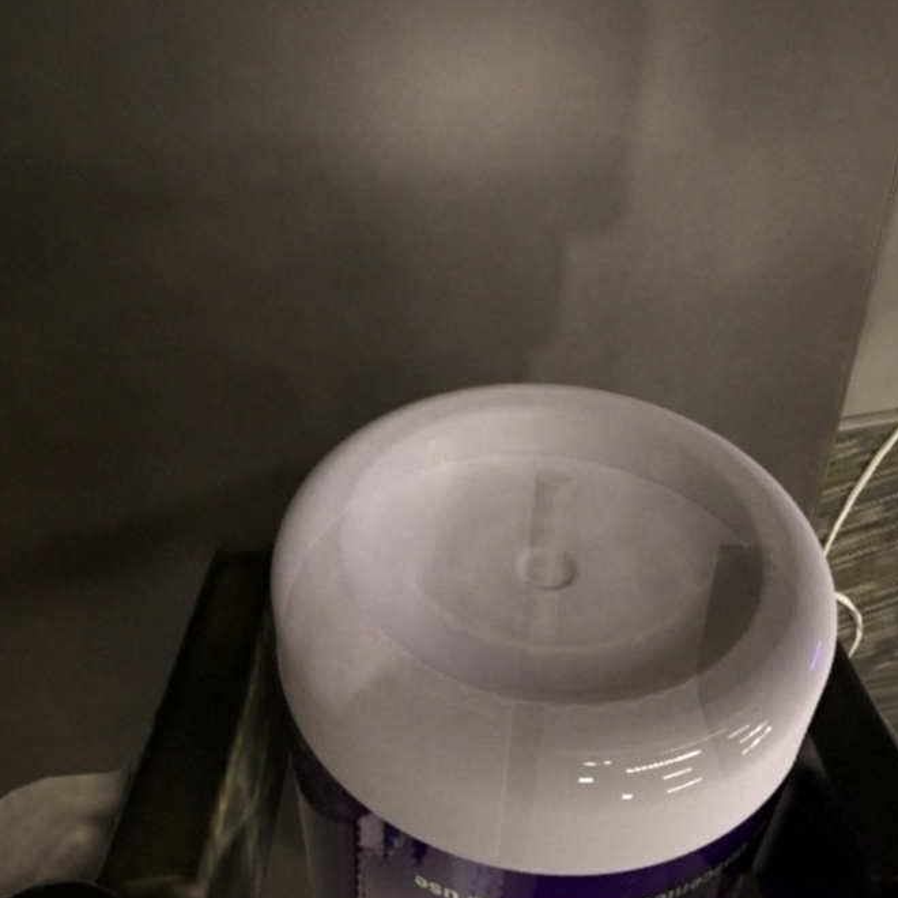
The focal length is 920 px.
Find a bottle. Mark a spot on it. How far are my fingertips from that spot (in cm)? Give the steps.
Where the fingertips would meet: at (497, 599), depth: about 10.0 cm
Bottle: at (543, 693), depth: about 6.6 cm
Forward = object depth - fingertip depth = 6.6 - 10.0 = -3.4 cm
Right of the fingertips: about 0.1 cm
Down from the fingertips: about 0.0 cm
Total distance = sqrt(forward^2 + right^2 + down^2) = sqrt((-3.4)^2 + 0.1^2 + 0.0^2) = 3.4 cm
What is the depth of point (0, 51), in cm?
9.8
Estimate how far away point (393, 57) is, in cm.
10.6
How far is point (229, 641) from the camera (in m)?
0.080
